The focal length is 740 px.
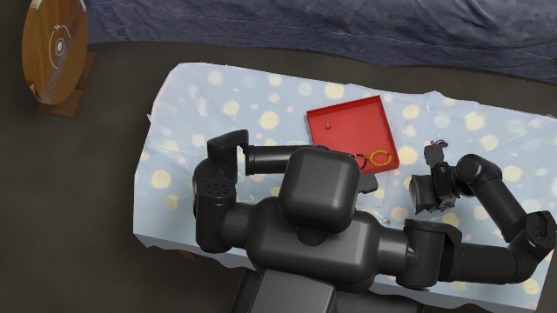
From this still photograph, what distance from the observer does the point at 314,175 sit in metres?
1.442

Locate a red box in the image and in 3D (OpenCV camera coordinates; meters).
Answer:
(368, 127), at (0.286, -0.093, 2.341)

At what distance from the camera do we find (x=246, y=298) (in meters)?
2.355

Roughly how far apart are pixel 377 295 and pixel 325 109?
1.993 ft

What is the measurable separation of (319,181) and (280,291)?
0.270m

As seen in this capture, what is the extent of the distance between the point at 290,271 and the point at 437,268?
30.6cm

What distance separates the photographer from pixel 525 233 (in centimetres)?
165.8

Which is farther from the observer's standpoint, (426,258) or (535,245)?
(535,245)

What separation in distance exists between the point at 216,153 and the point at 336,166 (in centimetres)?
50.0

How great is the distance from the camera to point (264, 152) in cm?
192.8

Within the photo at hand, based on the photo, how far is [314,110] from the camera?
233.5cm

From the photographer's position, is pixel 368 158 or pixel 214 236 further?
pixel 368 158

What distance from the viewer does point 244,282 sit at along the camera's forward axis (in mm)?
2378

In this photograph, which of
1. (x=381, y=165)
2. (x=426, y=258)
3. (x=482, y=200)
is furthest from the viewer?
(x=381, y=165)

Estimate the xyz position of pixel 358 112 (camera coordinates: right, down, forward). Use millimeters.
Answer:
(255, -141, 2364)

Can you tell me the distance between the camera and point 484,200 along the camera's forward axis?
180.3cm

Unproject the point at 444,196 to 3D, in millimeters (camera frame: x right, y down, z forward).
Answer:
(425, 104, 1893)

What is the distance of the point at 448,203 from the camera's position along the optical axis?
1943mm
